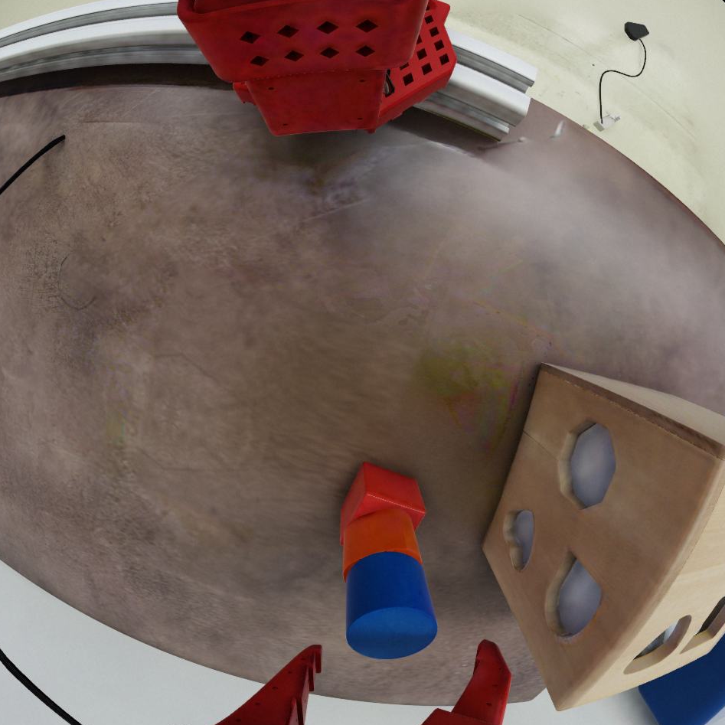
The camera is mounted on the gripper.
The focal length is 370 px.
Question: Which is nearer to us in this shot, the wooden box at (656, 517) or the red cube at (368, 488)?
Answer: the wooden box

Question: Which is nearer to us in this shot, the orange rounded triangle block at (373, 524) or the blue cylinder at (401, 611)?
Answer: the blue cylinder

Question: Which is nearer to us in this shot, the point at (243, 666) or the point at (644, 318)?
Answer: the point at (644, 318)

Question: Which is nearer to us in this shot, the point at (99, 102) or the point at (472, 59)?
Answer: the point at (472, 59)

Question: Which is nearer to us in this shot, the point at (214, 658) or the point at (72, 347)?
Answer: the point at (72, 347)

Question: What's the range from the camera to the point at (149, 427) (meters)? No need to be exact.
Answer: Roughly 0.21 meters from the viewpoint.

